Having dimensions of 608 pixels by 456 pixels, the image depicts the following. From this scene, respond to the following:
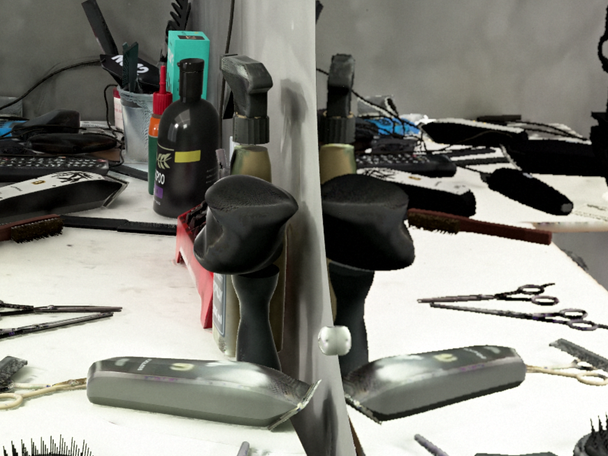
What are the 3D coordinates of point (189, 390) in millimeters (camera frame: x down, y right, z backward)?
(121, -85, -1033)

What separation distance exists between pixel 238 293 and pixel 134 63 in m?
0.686

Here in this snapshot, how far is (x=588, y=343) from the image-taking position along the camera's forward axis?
51.0cm

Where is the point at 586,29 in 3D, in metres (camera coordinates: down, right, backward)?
(-0.073, 0.104, -0.506)

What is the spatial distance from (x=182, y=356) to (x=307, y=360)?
10.7 cm

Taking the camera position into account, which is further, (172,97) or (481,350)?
(172,97)

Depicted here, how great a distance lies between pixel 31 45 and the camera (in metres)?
2.001

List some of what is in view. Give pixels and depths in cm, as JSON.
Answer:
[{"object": "hair clipper", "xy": [93, 187], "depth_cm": 158.5}, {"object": "grey clipper", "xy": [191, 389], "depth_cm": 103.3}, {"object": "black neck duster", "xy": [237, 249], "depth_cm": 105.4}, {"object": "brown cleaning brush", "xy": [5, 232], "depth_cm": 146.4}]

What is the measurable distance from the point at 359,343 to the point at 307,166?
25.5 centimetres

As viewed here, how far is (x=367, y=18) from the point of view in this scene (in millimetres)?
870

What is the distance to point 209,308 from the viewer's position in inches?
48.36

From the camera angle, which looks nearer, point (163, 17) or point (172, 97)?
point (172, 97)

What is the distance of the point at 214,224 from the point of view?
1077 mm

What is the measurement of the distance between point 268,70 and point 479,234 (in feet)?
2.075

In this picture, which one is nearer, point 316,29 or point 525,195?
point 525,195

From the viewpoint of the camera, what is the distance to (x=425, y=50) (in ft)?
2.402

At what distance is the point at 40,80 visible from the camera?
2.006 metres

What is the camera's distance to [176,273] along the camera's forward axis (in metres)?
1.389
